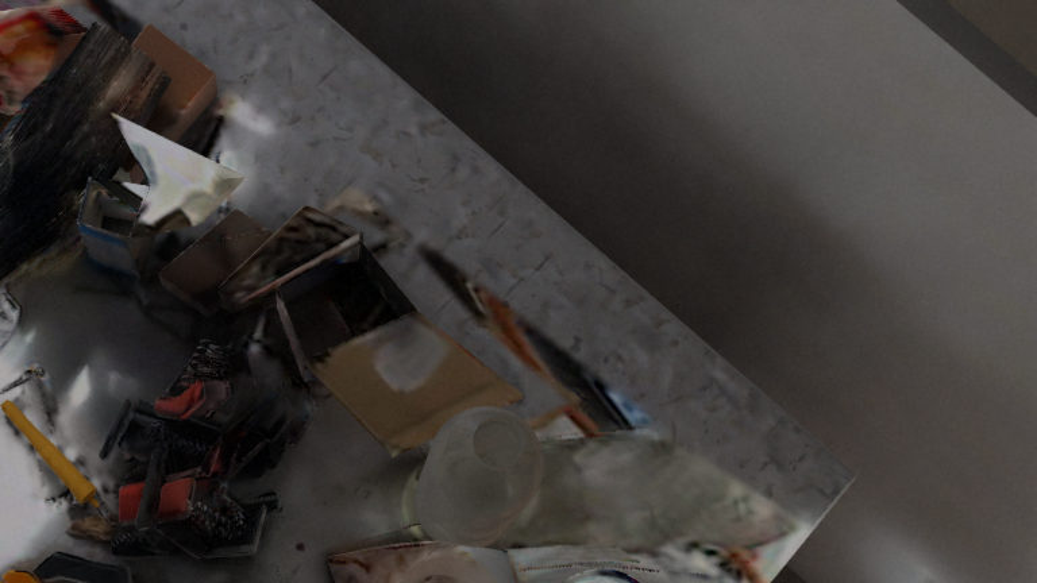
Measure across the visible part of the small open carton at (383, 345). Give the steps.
True span ≈ 7.5 cm
Opposite edges: (335, 395), (417, 311)
Span in the image = sqrt((417 - 335)^2 + (395 - 311)^2) = 117 px
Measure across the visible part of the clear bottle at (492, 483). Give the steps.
True span ≈ 6.4 cm
Opposite edges: (426, 458), (531, 498)
Span in the image = sqrt((531 - 426)^2 + (498 - 458)^2) = 112 px
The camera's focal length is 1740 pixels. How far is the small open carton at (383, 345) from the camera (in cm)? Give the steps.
Distance from the camera = focal length * true span / span in the image = 1740 * 7.5 / 117 = 111.5 cm
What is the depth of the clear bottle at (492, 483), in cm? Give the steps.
Distance from the camera = focal length * true span / span in the image = 1740 * 6.4 / 112 = 99.4 cm
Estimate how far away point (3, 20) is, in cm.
111.2
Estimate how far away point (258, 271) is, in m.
1.123
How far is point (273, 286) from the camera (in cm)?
111.1
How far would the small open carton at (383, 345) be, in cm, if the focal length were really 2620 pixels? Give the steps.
Distance from the camera = focal length * true span / span in the image = 2620 * 7.5 / 117 = 167.9 cm
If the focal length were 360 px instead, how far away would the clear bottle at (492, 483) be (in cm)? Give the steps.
Distance from the camera = focal length * true span / span in the image = 360 * 6.4 / 112 = 20.6 cm
